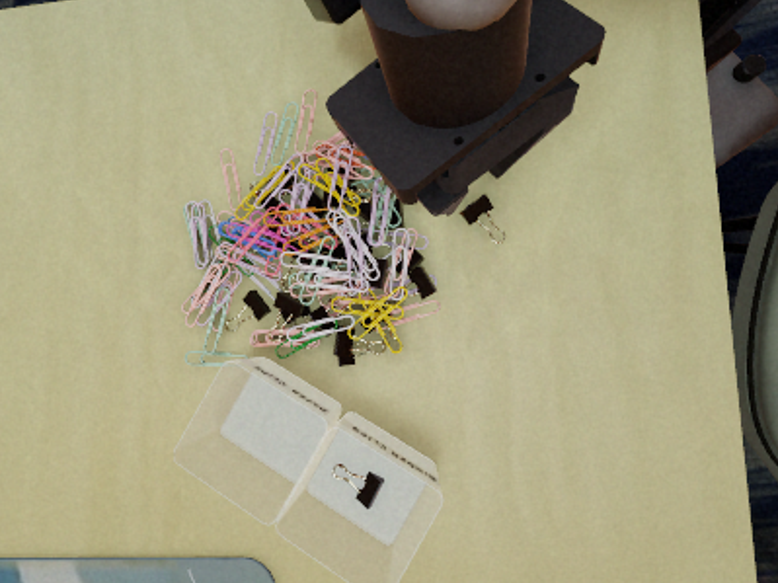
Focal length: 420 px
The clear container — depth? 0.288 metres
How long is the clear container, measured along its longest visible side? 0.154 metres
